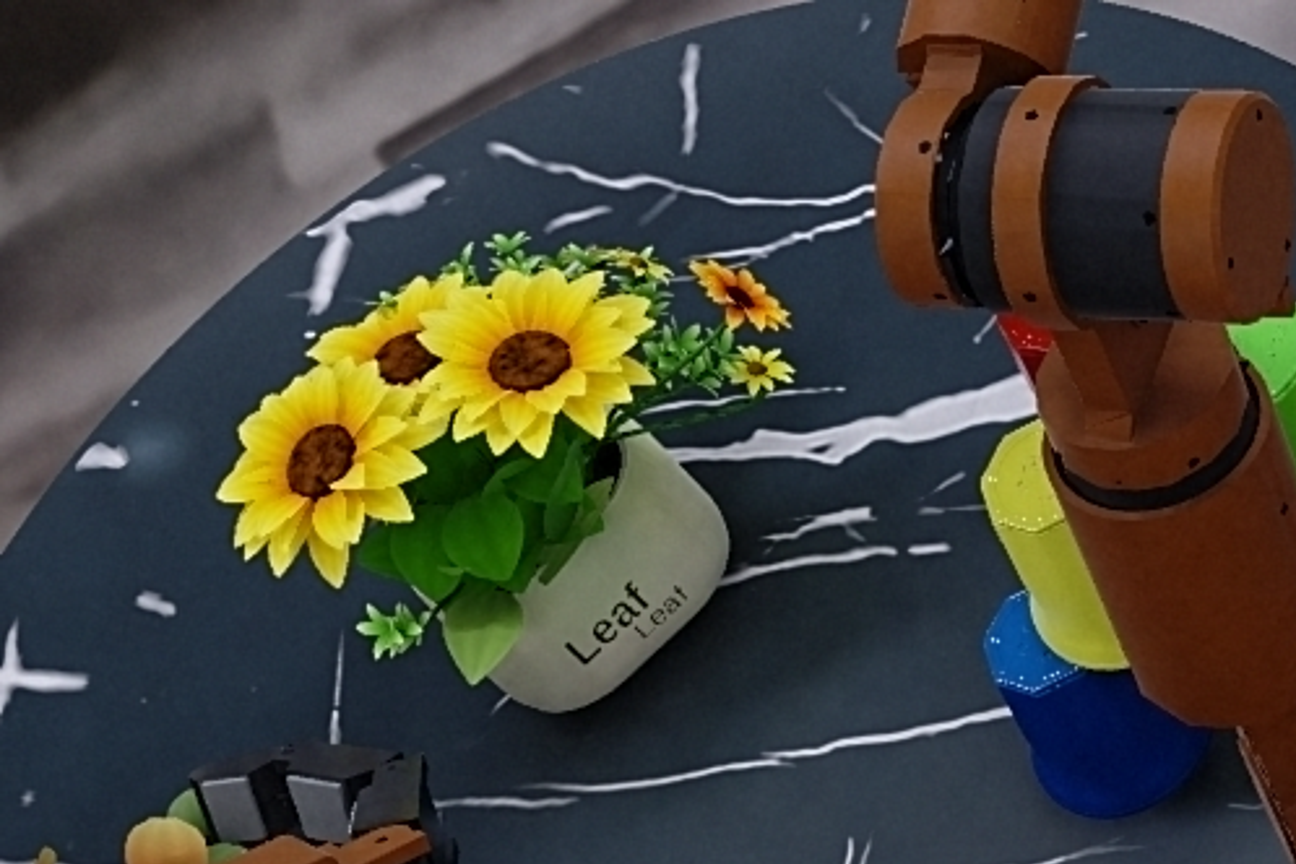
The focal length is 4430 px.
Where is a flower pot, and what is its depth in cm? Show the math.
Pixel: (594, 516)
Opposite edges: (300, 377), (723, 518)
Apparent size = √((723 − 300)² + (518 − 377)²) = 446 px
Physical size ≈ 17.9 cm
Distance from the camera = focal length × physical size ÷ apparent size = 4430 × 17.9 ÷ 446 = 177.8 cm
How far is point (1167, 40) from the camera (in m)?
1.82
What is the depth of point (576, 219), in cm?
191.6
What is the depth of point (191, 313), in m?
3.04
